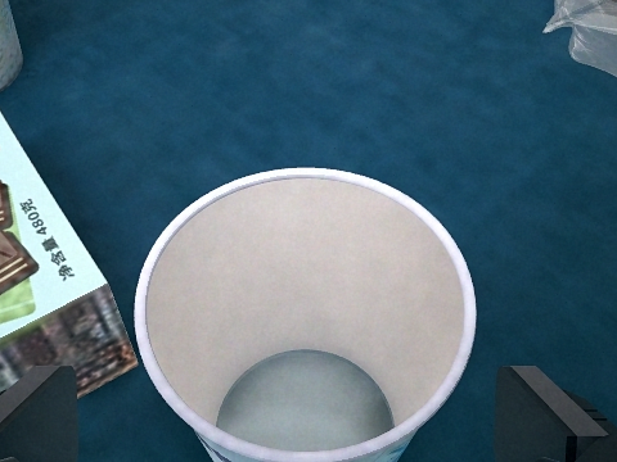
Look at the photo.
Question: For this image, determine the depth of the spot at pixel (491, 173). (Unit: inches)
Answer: approx. 11.1 inches

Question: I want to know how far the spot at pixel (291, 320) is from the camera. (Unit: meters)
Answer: approx. 0.215 meters

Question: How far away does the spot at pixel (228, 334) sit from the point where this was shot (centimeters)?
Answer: approx. 20.3 centimeters

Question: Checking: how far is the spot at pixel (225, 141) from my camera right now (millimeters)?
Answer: approx. 293 millimeters

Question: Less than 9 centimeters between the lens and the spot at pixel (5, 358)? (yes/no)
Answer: no

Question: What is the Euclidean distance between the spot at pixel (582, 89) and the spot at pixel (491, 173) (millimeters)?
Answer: approx. 70 millimeters

